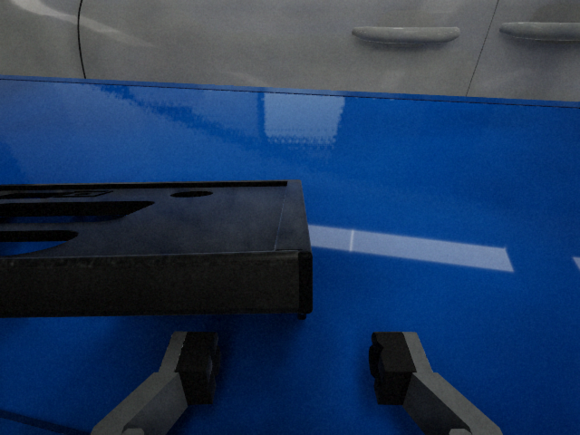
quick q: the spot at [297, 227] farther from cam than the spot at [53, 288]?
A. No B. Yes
B.
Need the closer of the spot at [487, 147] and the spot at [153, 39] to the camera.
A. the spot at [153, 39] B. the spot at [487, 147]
B.
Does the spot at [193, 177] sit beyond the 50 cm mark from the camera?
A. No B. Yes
A.
